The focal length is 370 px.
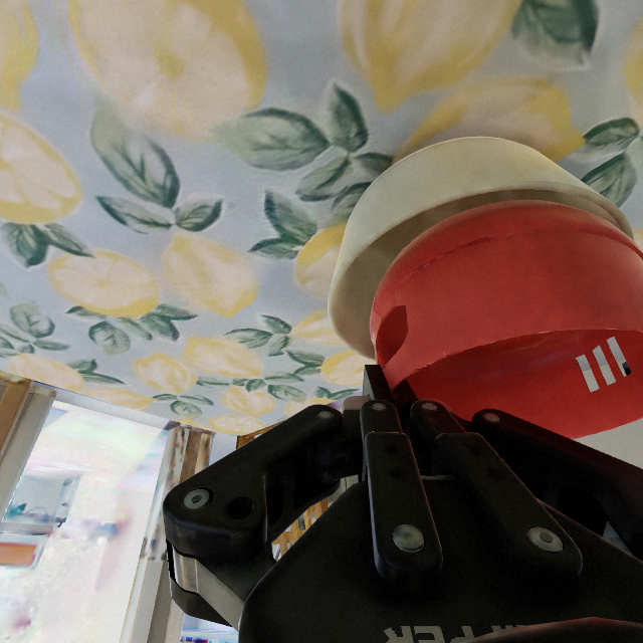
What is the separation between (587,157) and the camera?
19.8 centimetres

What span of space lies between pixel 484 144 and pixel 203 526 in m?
0.182

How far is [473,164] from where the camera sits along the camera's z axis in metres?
0.154

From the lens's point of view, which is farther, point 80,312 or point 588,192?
point 80,312

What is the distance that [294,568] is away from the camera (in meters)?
0.069

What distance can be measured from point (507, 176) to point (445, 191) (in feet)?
0.077

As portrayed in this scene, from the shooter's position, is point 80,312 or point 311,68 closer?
point 311,68

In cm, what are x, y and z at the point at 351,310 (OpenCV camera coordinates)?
(1.9, -0.7, 23.2)

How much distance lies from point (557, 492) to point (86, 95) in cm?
24.1

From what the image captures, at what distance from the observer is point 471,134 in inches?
7.39

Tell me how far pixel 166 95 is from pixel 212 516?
0.592 feet

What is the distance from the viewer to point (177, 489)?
84 mm

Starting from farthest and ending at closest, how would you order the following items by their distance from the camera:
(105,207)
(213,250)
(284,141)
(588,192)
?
(213,250) > (105,207) > (284,141) > (588,192)

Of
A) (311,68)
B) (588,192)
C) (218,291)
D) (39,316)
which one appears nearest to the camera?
(588,192)

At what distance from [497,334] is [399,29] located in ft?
0.429

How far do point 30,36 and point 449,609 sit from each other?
0.236 metres

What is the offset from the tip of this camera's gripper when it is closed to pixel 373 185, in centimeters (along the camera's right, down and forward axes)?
(0.0, -10.0, 2.2)

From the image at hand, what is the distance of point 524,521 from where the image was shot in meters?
0.073

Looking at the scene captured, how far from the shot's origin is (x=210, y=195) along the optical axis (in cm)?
21.6

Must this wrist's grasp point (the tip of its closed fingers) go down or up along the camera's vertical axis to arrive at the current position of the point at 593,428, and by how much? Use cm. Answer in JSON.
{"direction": "down", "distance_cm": 2.3}

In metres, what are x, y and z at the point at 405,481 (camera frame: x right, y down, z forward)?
(0.019, 0.036, 0.082)

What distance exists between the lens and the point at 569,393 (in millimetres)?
198

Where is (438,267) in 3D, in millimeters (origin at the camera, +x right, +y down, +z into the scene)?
(45, -21, 143)

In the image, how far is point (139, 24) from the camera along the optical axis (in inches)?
5.91

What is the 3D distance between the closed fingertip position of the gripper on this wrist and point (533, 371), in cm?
10.7

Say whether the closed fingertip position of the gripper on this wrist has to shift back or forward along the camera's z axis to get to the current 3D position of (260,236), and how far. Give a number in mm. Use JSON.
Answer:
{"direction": "forward", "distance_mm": 71}

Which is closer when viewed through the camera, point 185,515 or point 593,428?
point 185,515
